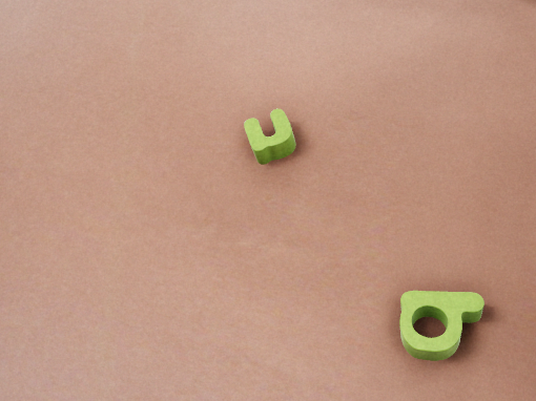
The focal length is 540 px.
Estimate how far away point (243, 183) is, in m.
0.263
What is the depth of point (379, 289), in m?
0.221
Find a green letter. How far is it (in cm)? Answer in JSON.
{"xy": [435, 303], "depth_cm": 20.2}
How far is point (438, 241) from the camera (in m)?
0.231
